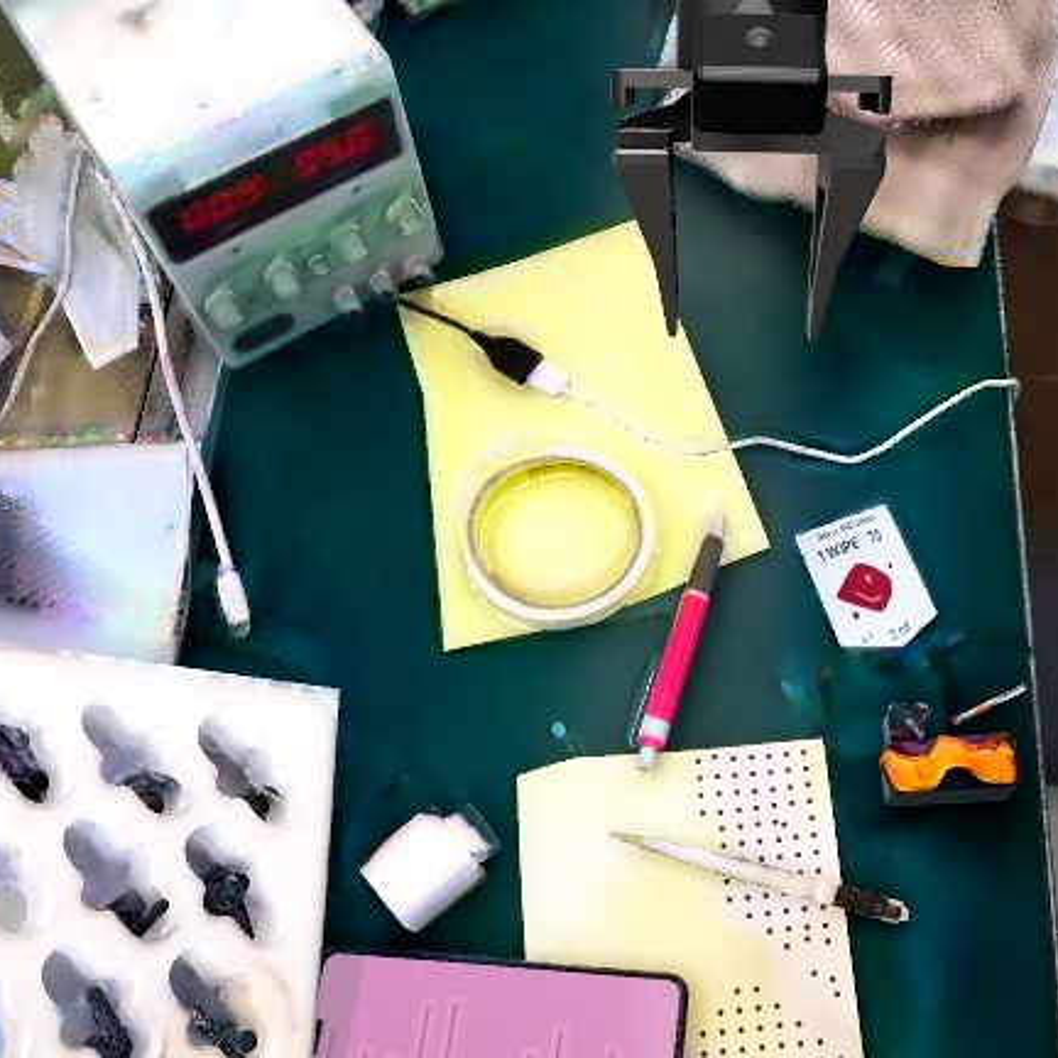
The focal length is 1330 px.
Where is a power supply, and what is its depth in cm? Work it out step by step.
Pixel: (307, 228)
Endpoints: (120, 198), (378, 41)
Span in pixels = √((378 - 120)² + (198 - 41)²) = 302 px
True span ≈ 13.3 cm
Distance from the camera = focal length · true span / span in pixels = 1330 · 13.3 / 302 = 58.6 cm
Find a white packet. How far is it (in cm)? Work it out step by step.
Pixel: (892, 608)
Endpoints: (842, 519), (896, 646)
Span in pixels = √((896 - 842)² + (646 - 519)²) = 138 px
True span ≈ 7.2 cm
Distance from the camera = focal length · true span / span in pixels = 1330 · 7.2 / 138 = 69.4 cm
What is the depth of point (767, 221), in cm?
76.2
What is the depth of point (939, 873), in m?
0.608
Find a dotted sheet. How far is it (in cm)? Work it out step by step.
Pixel: (750, 953)
Endpoints: (524, 922), (810, 900)
Span in pixels = √((810 - 524)² + (922 - 900)²) = 287 px
True span ≈ 12.8 cm
Distance from the camera = focal length · true span / span in pixels = 1330 · 12.8 / 287 = 59.3 cm
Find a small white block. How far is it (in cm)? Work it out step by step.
Pixel: (422, 870)
Endpoints: (382, 901), (484, 821)
Span in pixels = √((484 - 382)² + (901 - 821)²) = 130 px
True span ≈ 5.4 cm
Distance from the camera = focal length · true span / span in pixels = 1330 · 5.4 / 130 = 55.2 cm
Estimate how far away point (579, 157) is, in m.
0.779
